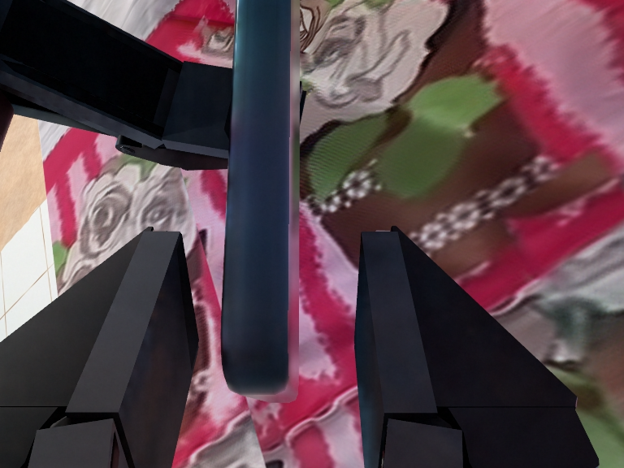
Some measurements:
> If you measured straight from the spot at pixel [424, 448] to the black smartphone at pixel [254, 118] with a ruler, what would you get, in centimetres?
About 4.8 cm apart.
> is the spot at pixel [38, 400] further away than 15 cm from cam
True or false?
false
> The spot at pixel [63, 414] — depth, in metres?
Approximately 0.065 m.
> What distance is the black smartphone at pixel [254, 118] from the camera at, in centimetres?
It's roughly 7.9 cm from the lens.
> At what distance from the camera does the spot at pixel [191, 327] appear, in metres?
Approximately 0.101 m.
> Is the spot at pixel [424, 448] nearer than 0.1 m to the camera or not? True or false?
true
